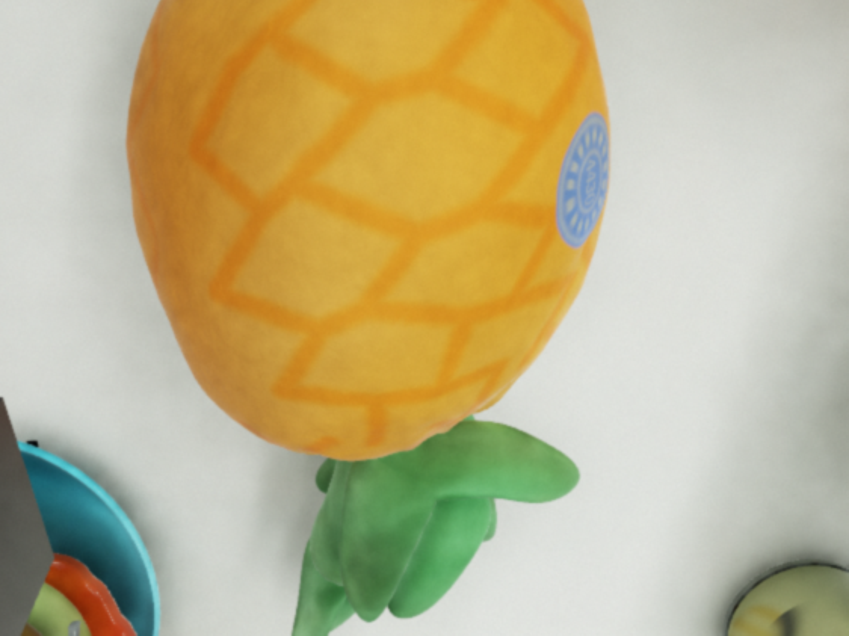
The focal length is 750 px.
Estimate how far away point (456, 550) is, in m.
0.158
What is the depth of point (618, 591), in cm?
21.3
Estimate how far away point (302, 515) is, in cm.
20.6
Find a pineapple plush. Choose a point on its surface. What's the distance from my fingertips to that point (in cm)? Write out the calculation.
Where the fingertips would meet: pixel (465, 394), depth ≈ 8.3 cm
Pineapple plush: pixel (379, 254), depth ≈ 10.0 cm
Ahead = object depth − fingertip depth = 10.0 − 8.3 = 1.7 cm
Right of the fingertips ≈ -0.9 cm
Down from the fingertips ≈ -1.6 cm
Distance = √(ahead² + right² + down²) = √(1.7² + (-0.9)² + (-1.6)²) = 2.5 cm
